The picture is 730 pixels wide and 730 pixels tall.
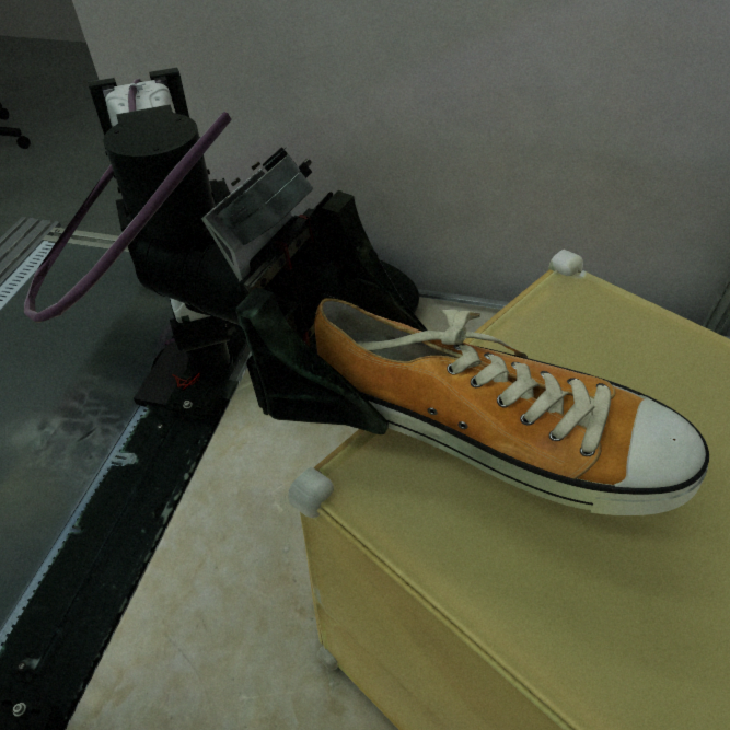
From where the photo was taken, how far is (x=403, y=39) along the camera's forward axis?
0.88 meters

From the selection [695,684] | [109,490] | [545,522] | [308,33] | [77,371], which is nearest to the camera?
[695,684]

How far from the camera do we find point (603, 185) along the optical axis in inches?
38.03

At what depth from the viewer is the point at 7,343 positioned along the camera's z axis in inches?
41.28

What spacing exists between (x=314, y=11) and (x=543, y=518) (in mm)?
772

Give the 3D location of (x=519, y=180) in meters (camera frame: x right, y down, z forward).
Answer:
(0.241, -0.288, 0.991)

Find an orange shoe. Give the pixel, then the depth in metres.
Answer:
[557, 417], 0.355 metres

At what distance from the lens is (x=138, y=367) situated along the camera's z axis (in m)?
1.01

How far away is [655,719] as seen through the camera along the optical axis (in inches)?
13.25

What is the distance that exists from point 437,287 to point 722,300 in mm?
473

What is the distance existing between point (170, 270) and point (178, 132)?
0.09 metres

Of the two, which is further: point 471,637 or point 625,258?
point 625,258

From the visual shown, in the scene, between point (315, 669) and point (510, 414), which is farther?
point (315, 669)

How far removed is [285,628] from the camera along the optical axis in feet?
2.36

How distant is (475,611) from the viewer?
377mm

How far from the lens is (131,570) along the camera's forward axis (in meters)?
0.77

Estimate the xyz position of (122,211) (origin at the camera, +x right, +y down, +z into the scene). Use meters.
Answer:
(-0.184, -0.116, 0.472)

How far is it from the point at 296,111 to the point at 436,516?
2.543 ft
